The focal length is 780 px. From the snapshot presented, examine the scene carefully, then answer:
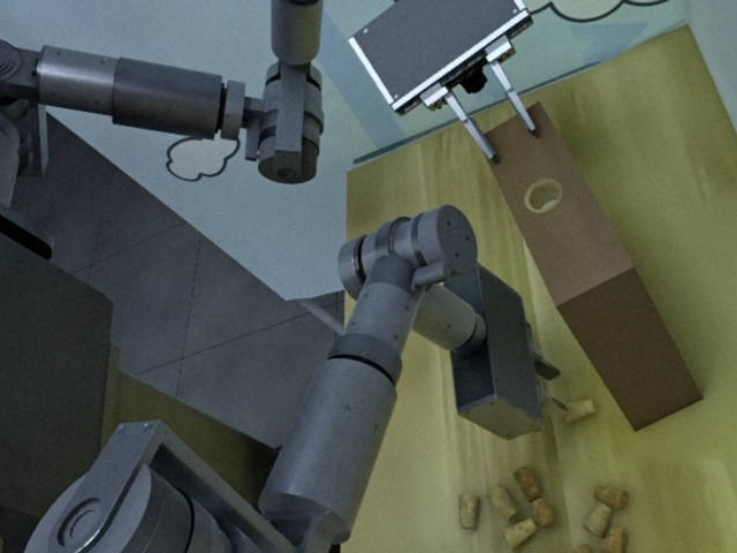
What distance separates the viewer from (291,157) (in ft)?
3.100

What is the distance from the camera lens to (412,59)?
0.729 metres

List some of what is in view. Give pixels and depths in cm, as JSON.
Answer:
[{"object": "brown cork", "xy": [620, 500], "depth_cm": 77.7}, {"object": "brown wooden box", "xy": [538, 187], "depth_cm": 70.9}, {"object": "tan cork", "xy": [503, 497], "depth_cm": 84.7}, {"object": "pale cork", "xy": [529, 525], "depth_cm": 82.0}]

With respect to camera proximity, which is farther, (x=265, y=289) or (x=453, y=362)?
(x=265, y=289)

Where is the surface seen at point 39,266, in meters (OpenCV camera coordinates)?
(-0.339, -0.010, 0.807)

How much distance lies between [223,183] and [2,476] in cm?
77.1

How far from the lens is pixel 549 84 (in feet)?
3.784

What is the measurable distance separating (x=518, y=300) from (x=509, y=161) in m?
0.153

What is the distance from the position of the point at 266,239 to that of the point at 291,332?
0.834m

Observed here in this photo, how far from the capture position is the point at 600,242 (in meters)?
0.640

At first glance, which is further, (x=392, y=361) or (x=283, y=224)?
(x=283, y=224)

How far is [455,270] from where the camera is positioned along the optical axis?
0.581 meters

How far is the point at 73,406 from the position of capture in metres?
0.763

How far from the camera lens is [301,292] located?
1.636 metres

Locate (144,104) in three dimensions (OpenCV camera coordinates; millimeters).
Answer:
(-267, -205, 930)

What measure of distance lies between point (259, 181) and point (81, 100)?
0.475m

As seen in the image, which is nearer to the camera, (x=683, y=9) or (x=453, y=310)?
(x=453, y=310)

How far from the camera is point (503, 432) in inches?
29.14
